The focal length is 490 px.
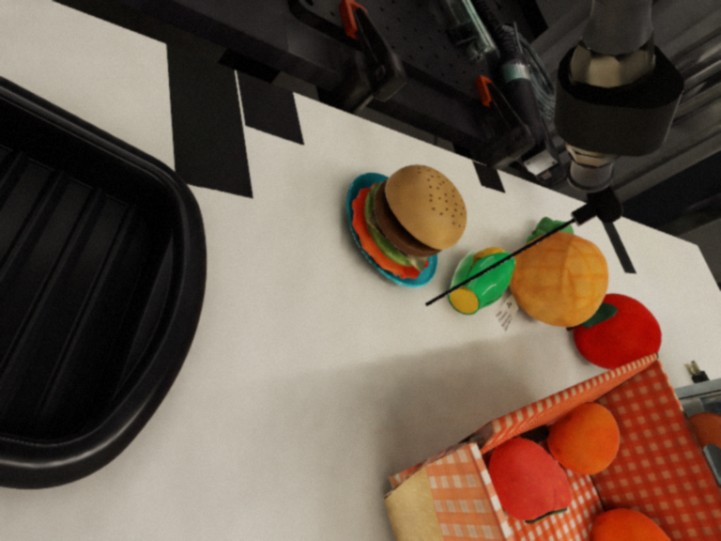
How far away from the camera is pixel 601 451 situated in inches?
14.26

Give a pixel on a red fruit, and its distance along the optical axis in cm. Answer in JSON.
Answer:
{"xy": [531, 482], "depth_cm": 30.8}

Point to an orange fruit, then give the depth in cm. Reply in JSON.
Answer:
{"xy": [596, 432], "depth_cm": 36.3}

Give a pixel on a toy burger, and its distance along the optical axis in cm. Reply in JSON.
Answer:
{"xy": [437, 222], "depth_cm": 32.6}

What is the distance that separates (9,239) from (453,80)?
1.516 feet

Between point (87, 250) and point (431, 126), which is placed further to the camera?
point (431, 126)

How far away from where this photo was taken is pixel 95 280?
0.229 m

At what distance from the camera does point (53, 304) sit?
0.213m

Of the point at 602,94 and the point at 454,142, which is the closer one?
the point at 602,94

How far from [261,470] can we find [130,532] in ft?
0.211

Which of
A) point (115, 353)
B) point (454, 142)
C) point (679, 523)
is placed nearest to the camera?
point (115, 353)

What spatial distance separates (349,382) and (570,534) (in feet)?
0.715

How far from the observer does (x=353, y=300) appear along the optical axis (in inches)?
13.32

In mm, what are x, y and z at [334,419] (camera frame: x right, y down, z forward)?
(-15, 87, 288)

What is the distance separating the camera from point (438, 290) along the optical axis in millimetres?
407

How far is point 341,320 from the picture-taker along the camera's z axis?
0.323 m

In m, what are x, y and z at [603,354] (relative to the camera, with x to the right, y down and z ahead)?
(0.244, 0.085, 0.494)

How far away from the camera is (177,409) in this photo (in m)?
0.233

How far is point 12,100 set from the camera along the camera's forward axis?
0.207 metres

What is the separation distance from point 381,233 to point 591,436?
21.6 cm
